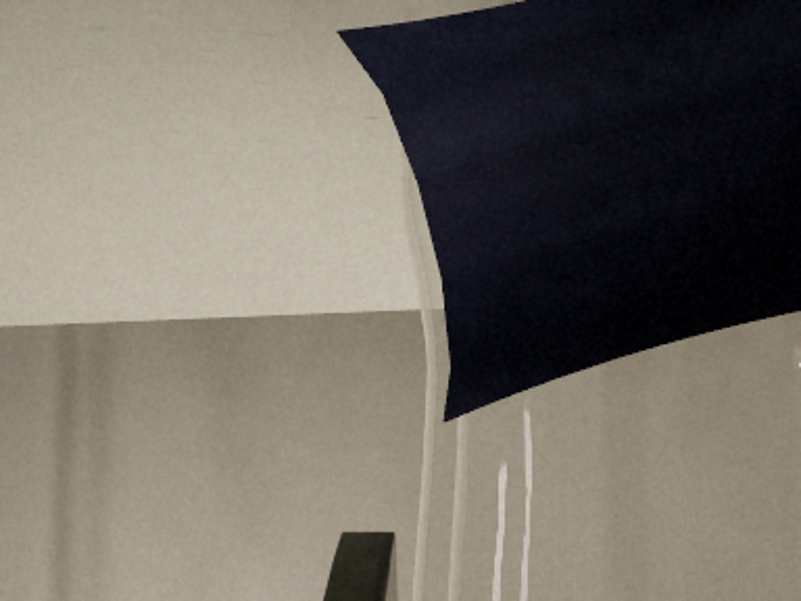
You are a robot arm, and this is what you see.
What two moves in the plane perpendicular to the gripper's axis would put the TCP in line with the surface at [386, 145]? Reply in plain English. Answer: Shift 4.9 cm left and 5.2 cm up.
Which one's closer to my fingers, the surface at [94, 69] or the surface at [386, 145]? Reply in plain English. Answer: The closer one is the surface at [386, 145].
